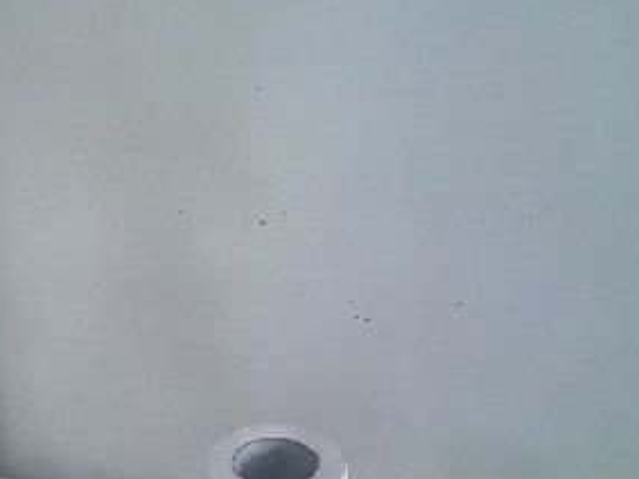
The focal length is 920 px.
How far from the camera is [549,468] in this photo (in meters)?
0.955

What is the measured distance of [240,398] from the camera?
1.053 m

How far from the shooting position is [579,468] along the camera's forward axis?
945mm

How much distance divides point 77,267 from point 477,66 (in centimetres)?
51.3

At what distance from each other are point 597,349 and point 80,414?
0.616 metres

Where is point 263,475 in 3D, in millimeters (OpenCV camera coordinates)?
(-36, 145, 574)

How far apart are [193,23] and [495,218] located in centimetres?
34.8

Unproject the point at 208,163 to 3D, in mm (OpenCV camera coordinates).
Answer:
(-116, -80, 966)

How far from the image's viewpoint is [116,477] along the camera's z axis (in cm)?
116.0

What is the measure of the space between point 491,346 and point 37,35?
0.577 m

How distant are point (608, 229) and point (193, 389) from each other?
0.484 m

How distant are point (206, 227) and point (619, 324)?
0.409 m

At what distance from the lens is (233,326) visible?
3.357ft

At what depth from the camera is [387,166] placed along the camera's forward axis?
0.904 meters

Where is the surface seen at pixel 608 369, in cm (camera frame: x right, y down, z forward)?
(25.8, 11.8, 90.2)

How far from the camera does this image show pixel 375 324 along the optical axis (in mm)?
965

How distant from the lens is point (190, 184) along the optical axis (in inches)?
38.63

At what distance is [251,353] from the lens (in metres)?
1.027
